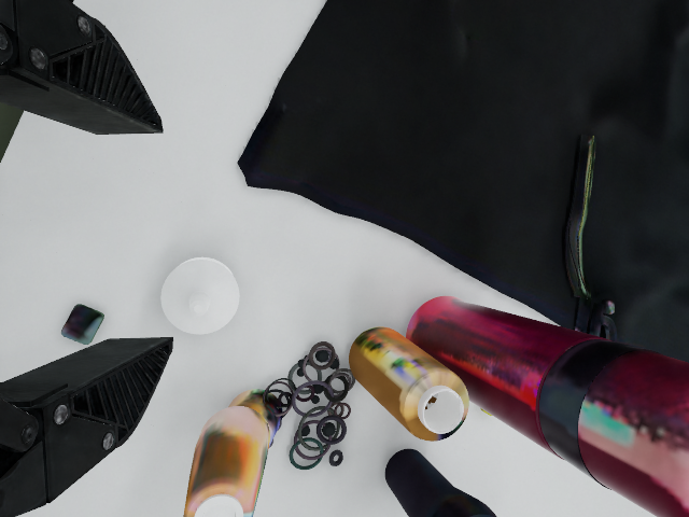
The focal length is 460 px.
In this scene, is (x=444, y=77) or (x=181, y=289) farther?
(x=444, y=77)

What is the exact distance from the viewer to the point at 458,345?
0.309 metres

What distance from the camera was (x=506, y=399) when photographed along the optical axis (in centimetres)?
25.5

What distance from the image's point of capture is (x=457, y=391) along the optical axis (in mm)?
275

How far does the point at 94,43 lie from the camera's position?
0.436 ft

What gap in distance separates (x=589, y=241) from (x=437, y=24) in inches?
9.24

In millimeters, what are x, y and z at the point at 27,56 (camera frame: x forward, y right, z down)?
(107, -73, -47)

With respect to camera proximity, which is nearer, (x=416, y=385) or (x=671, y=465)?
(x=671, y=465)

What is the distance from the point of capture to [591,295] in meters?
0.428

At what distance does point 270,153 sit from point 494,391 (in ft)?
0.731

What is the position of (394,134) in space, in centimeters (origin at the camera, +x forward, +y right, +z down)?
(37.1, 4.0, -10.0)

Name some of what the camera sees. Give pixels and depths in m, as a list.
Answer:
- white container (188,296): 0.286 m
- pink flask (549,382): 0.228 m
- small dark square (84,319): 0.315 m
- long dark strip (584,168): 0.416 m

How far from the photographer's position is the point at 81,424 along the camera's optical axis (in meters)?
0.124

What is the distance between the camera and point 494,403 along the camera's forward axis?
0.269 meters

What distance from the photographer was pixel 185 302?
28.7 centimetres

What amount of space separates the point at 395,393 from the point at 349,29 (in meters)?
0.270

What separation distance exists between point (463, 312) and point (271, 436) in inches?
6.49

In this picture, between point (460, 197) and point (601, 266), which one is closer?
point (460, 197)
